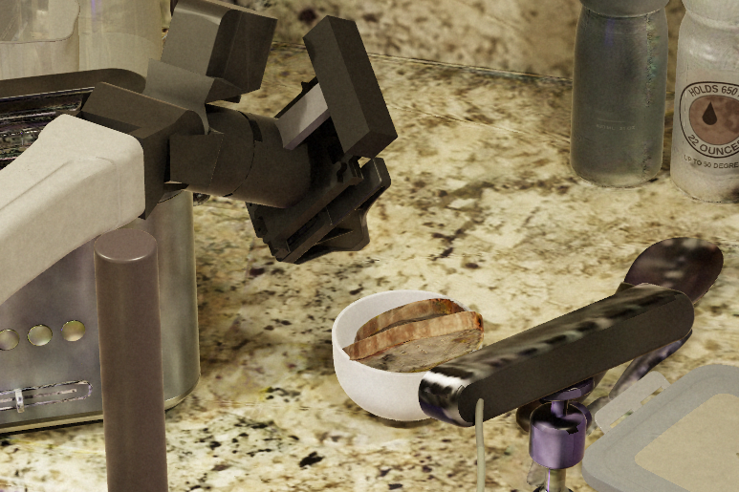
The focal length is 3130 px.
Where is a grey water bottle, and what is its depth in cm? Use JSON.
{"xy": [614, 98], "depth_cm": 241.9}
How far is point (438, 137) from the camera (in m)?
2.546
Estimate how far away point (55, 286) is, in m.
2.153
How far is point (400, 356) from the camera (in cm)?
218.5
